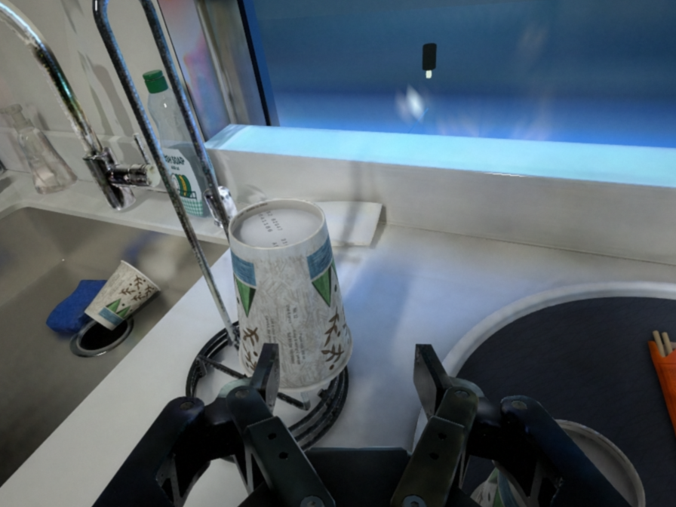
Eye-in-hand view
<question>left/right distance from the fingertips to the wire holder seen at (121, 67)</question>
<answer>Left by 0.118 meters</answer>
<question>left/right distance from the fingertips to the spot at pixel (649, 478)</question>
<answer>Right by 0.227 meters</answer>
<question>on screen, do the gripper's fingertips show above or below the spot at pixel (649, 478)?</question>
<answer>Above</answer>
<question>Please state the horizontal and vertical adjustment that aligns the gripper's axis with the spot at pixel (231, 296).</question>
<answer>Left by 0.140 meters, down by 0.103 meters</answer>
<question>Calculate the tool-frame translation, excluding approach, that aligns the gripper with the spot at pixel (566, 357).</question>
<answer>Right by 0.215 meters, down by 0.098 meters</answer>
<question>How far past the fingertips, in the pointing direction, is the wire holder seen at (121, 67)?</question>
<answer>0.058 meters</answer>
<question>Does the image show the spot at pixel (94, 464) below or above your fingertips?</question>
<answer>Below</answer>
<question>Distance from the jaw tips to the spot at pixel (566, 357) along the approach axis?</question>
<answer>0.159 meters</answer>
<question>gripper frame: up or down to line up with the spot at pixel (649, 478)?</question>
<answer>Down</answer>
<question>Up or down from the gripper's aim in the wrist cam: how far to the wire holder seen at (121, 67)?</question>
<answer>Up by 0.136 meters</answer>
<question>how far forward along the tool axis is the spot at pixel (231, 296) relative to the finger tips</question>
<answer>0.318 meters</answer>
